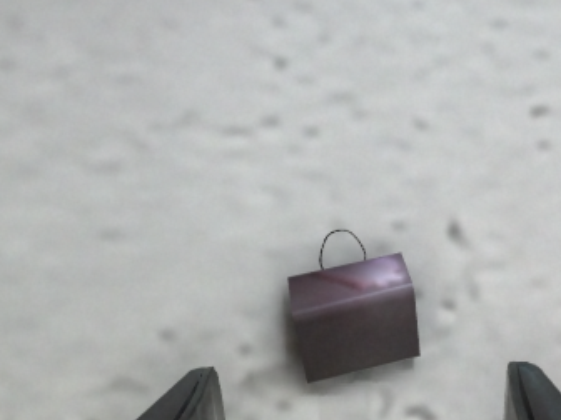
The surface at (x=361, y=90) — depth? Tell me briefly. Answer: Close to 4.8in.
Given 8.8in, is the small dark block at (x=339, y=307) nearer the camera than that? Reply YES or NO. Answer: YES
Measure how far the surface at (x=403, y=232) and the small dark block at (x=339, y=307) are from each other. Tell me briefly. Answer: Looks like 0.8in.
Estimate the camera's range to the surface at (x=480, y=347). Tell me briefly. Answer: Depth: 4.9in.
Let me know whether the surface at (x=403, y=232) is farther from the camera than 9in. Reply YES or NO. Answer: NO
